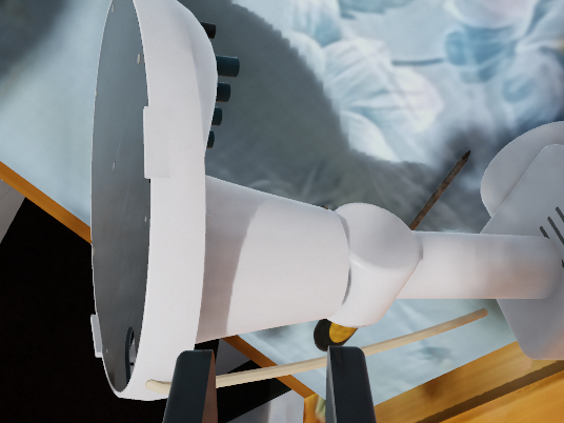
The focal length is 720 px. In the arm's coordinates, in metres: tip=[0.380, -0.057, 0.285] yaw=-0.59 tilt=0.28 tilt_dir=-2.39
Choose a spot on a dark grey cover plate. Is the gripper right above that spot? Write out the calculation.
Dark grey cover plate: at (121, 156)
Where the gripper would land: above the image
Offset right in the image ≈ -0.087 m
Offset up in the image ≈ -0.086 m
Image right, in the arm's axes = (cos(yaw), sin(yaw)) = (cos(-0.59), sin(-0.59)) = (0.831, -0.556)
Image up, in the arm's axes = (-sin(yaw), cos(yaw)) = (0.556, 0.831)
Move = offset right × image right + offset up × image up = -0.087 × (0.831, -0.556) + (-0.086) × (0.556, 0.831) = (-0.120, -0.023) m
Goal = tip + move = (0.380, -0.057) + (-0.120, -0.023) = (0.260, -0.080) m
Length of the move = √((-0.120)² + (-0.023)²) = 0.122 m
Lined up (within 0.02 m)? 0.122 ≥ 0.02, so no
